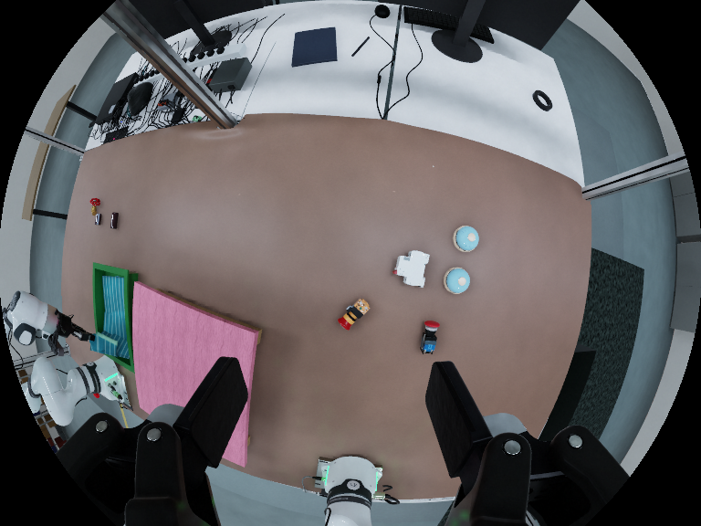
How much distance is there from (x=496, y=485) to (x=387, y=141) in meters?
0.660

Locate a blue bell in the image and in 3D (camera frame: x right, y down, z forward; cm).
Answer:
(455,277), at (24.2, 3.3, 52.6)

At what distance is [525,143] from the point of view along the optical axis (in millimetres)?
558

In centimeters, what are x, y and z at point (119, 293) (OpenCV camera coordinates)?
(-85.4, 11.3, 60.0)

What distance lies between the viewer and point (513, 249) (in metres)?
0.555

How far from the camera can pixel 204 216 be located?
598 millimetres

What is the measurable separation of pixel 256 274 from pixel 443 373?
1.915ft

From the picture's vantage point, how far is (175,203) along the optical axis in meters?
0.605

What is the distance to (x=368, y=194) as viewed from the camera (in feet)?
1.888

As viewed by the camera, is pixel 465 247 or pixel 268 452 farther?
pixel 268 452

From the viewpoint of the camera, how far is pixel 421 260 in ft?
1.749

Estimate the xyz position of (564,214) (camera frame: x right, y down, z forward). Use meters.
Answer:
(0.676, -0.154, 0.544)

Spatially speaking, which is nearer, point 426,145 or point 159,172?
point 426,145

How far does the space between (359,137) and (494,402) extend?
84.8cm

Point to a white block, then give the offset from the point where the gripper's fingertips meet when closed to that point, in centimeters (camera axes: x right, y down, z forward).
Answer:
(413, 267), offset (14.7, -3.4, 44.5)

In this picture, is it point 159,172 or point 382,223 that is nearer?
point 382,223

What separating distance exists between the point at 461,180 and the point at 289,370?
0.671 meters

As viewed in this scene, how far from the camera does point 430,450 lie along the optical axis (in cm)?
55.9

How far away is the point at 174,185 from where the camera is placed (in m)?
0.606
